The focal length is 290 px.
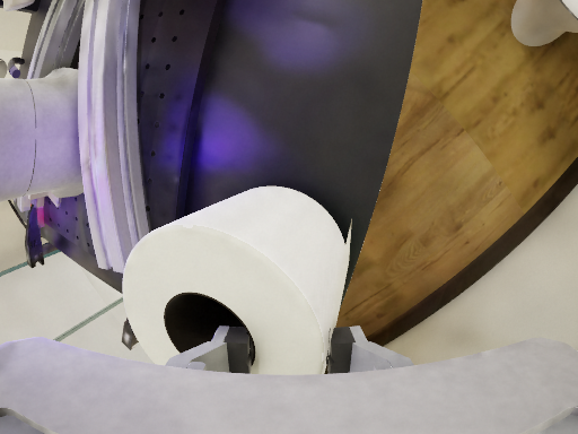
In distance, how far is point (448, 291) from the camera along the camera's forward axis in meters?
0.845

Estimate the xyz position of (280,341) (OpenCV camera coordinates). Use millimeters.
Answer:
(-3, 49, 107)

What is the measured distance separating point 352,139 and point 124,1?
24.3 cm

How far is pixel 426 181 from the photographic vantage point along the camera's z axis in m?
0.854

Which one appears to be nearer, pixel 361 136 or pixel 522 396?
pixel 522 396

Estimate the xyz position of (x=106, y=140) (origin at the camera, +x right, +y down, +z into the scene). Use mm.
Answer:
(-143, -60, 191)

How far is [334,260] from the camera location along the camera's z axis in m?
0.153

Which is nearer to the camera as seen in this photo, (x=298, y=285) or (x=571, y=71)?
(x=298, y=285)

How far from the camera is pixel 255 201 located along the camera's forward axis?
14.9cm

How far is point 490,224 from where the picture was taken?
2.664ft

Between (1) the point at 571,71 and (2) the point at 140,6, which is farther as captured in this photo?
(1) the point at 571,71

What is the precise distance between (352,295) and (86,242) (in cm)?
90.7

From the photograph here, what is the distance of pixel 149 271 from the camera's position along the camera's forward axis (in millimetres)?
117

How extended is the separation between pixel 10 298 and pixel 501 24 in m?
2.524

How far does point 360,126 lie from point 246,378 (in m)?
0.171

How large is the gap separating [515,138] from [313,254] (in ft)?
3.213

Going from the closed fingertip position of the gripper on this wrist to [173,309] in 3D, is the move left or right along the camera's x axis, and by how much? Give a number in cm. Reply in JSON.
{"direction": "left", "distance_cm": 5.6}

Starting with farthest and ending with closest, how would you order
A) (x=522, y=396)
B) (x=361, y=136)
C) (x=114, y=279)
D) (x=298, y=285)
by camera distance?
(x=114, y=279) → (x=361, y=136) → (x=298, y=285) → (x=522, y=396)

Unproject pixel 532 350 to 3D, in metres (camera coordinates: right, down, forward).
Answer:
(0.079, 0.043, 0.064)

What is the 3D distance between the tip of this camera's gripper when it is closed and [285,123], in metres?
0.148

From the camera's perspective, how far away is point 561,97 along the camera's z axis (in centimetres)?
62.1

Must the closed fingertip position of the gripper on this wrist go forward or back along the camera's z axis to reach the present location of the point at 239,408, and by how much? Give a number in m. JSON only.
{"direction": "back", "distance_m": 0.067}

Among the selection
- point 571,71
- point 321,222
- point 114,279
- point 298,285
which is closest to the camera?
point 298,285

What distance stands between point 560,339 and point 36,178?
31.73 inches

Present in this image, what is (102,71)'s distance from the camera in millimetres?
176

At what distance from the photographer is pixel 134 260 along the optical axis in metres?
0.119

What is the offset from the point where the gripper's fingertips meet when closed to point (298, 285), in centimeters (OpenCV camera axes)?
(0.3, -3.1, -2.2)
